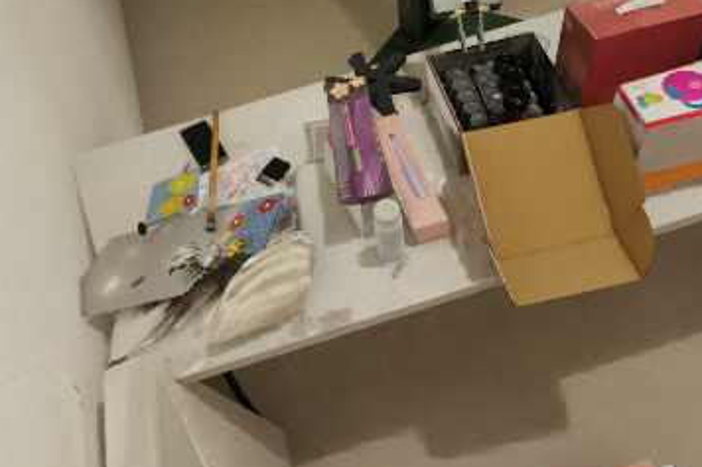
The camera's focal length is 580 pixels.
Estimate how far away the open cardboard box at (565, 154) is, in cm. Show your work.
Physical size ≈ 30.2 cm
Endpoints: (475, 191), (624, 131)
Size in the image = √((624 - 475)² + (191 - 131)²) = 161 px
Distance = focal length · physical size / size in the image = 580 · 30.2 / 161 = 108.8 cm
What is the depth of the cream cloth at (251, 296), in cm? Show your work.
Physical size ≈ 23.2 cm
Endpoints: (213, 320), (315, 259)
Size in the image = √((315 - 213)² + (320 - 259)²) = 119 px
Distance = focal length · physical size / size in the image = 580 · 23.2 / 119 = 113.1 cm
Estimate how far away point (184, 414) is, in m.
1.13
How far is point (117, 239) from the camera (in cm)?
134.0
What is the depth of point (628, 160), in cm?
111.2
